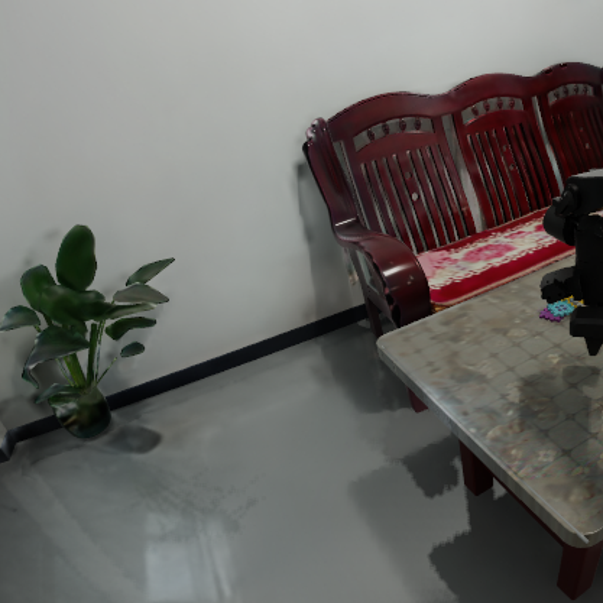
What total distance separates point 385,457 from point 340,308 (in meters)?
0.838

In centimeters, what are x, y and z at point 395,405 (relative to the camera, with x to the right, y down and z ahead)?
(30.2, 34.3, 151.8)

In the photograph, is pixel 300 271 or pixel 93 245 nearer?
pixel 93 245

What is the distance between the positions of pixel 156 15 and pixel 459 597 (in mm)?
1952

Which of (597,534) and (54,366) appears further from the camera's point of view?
(54,366)

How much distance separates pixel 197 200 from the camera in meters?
1.735

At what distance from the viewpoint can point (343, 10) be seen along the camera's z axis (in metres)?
1.574

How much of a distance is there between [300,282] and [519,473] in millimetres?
1424

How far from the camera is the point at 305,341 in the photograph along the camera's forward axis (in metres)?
2.045

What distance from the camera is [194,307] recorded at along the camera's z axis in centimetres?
188.8

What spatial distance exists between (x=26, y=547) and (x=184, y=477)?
64.1cm

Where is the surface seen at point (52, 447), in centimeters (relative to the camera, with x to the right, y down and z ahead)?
(-107.7, 62.1, 180.5)

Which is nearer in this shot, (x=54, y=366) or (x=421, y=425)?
(x=421, y=425)

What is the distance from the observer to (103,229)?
168.8 centimetres

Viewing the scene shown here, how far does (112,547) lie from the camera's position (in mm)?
1257

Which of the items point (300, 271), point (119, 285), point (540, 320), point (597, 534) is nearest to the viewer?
point (597, 534)

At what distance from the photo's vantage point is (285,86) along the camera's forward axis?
5.401ft

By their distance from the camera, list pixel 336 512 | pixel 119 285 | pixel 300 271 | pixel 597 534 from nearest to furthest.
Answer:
pixel 597 534 < pixel 336 512 < pixel 119 285 < pixel 300 271

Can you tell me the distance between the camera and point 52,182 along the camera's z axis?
62.09 inches

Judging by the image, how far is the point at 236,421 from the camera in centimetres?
167.7

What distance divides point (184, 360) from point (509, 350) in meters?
1.426

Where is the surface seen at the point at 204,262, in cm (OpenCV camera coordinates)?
(-37.8, -14.8, 183.1)

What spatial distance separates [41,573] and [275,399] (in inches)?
41.04
